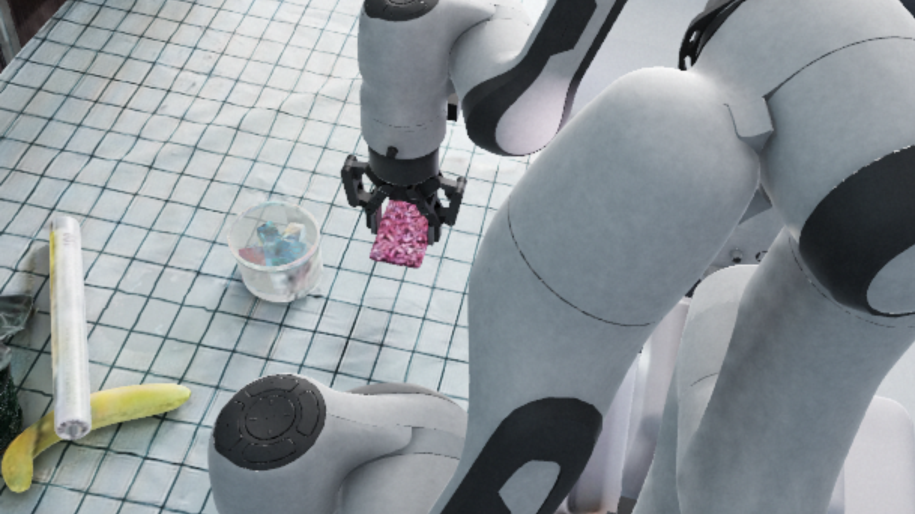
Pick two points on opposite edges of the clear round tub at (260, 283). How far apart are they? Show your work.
Actual size ≈ 8.8 cm
Edge pixels: (245, 284), (322, 270)
Size in the image = √((322 - 245)² + (284 - 270)²) = 78 px
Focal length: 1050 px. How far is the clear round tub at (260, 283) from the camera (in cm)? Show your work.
Depth = focal length × actual size / size in the image = 1050 × 8.8 / 78 = 118.5 cm
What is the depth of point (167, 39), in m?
1.487
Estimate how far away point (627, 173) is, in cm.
49.5
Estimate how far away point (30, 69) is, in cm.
140.9
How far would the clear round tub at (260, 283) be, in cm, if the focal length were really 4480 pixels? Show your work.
Depth = focal length × actual size / size in the image = 4480 × 8.8 / 78 = 505.4 cm
